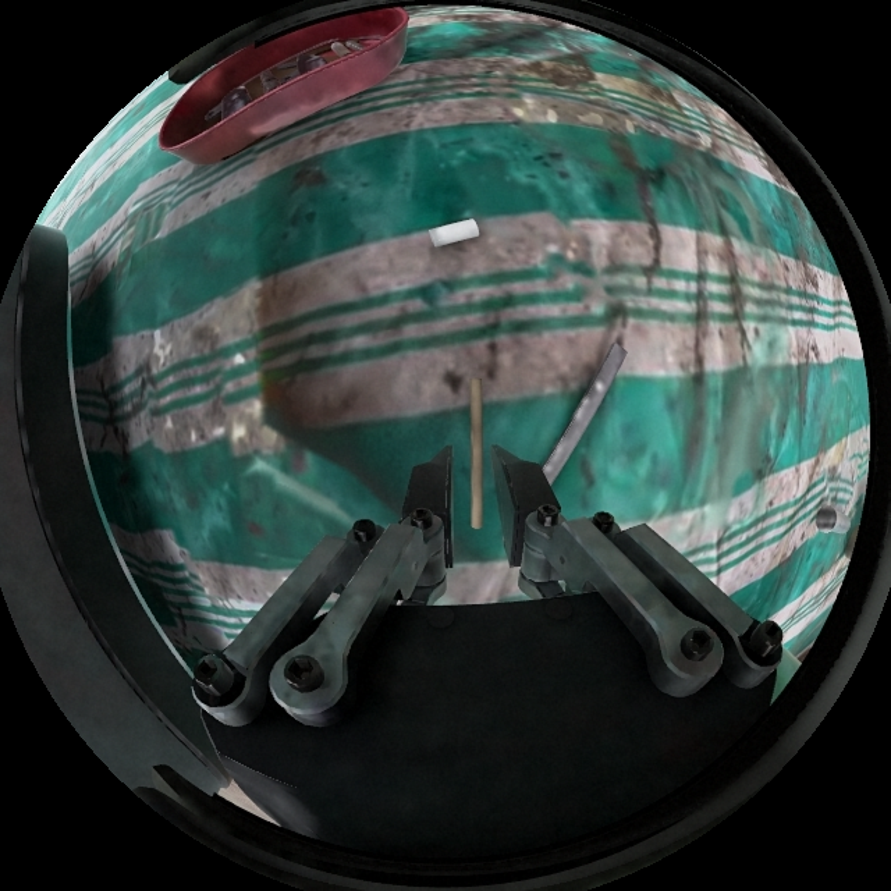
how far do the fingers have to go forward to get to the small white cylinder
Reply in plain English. Measured along the approach axis, the fingertips are short of the small white cylinder by 29 millimeters.
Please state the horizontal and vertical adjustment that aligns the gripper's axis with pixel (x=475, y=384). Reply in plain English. Aligning the claw with pixel (x=475, y=384) in gripper coordinates takes 2 millimeters to the right and 25 millimeters up.
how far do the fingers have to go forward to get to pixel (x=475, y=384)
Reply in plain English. Measured along the approach axis, the fingertips are short of pixel (x=475, y=384) by 15 millimeters.
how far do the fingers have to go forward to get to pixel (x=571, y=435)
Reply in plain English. Measured along the approach axis, the fingertips are short of pixel (x=571, y=435) by 10 millimeters.
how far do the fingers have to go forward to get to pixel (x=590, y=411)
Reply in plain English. Measured along the approach axis, the fingertips are short of pixel (x=590, y=411) by 13 millimeters.
